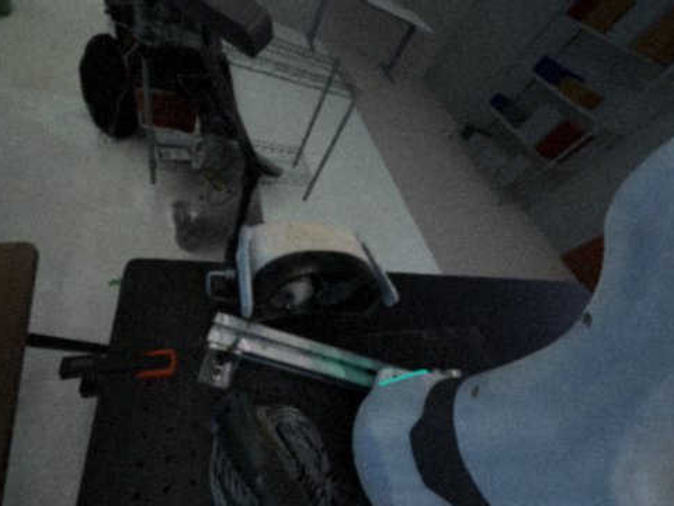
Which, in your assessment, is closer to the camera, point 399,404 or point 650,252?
point 650,252

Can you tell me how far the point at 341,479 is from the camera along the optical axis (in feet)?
1.098

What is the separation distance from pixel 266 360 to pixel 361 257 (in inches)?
7.03

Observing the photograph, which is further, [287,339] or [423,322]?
[423,322]

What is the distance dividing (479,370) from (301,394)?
348 mm

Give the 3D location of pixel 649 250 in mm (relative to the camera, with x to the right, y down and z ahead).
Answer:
(140, -1, 150)

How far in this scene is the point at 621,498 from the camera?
15.8 centimetres

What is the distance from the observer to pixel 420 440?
0.842 feet

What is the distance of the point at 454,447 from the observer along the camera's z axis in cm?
23.1

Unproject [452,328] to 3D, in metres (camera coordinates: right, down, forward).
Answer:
(0.213, 0.145, 0.576)

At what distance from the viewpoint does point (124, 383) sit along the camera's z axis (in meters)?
0.288

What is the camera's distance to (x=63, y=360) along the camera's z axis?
0.791 ft

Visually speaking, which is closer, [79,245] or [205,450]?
[205,450]

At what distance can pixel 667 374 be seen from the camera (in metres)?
0.141

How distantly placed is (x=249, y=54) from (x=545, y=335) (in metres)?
0.819

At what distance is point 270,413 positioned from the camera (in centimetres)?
32.6

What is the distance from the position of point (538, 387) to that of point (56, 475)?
115.8cm
